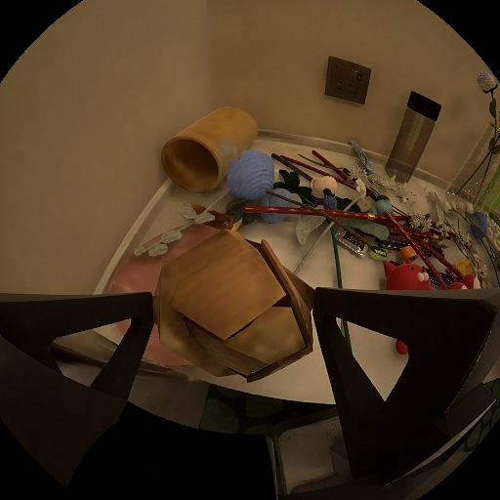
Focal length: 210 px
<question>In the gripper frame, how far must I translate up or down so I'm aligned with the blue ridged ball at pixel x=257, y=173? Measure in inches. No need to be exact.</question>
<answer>Move 3 inches up.</answer>
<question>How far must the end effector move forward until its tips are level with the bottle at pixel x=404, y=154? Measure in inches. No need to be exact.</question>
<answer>10 inches from the fingertips.</answer>
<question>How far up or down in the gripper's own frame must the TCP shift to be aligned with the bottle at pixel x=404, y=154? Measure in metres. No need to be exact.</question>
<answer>Shift 0.16 metres up.</answer>
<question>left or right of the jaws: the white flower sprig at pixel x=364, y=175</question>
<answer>Going by the photo, right.</answer>
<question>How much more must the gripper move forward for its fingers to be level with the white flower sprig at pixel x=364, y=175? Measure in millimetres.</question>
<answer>242 millimetres in the pointing direction.</answer>
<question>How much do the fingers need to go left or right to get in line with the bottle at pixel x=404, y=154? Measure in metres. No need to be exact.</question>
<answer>About 0.31 metres to the right.</answer>
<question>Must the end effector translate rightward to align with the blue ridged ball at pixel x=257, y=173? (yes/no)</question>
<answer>Yes.</answer>
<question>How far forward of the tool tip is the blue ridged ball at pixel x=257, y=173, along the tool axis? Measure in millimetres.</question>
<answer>164 millimetres along the approach axis.</answer>
